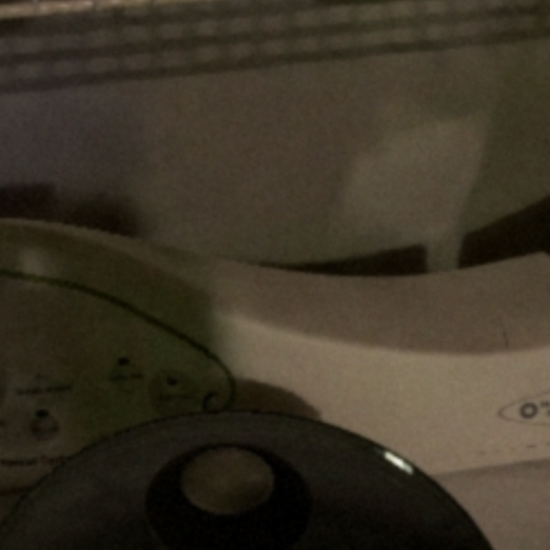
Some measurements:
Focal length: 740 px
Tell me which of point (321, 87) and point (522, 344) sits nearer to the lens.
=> Pretty sure it's point (522, 344).
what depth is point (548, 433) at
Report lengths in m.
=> It's 0.487 m away.
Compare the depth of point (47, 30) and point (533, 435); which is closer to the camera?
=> Point (533, 435) is in front.
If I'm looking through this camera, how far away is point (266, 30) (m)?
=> I'd say 0.676 m.
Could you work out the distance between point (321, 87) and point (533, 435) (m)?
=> ~0.382 m
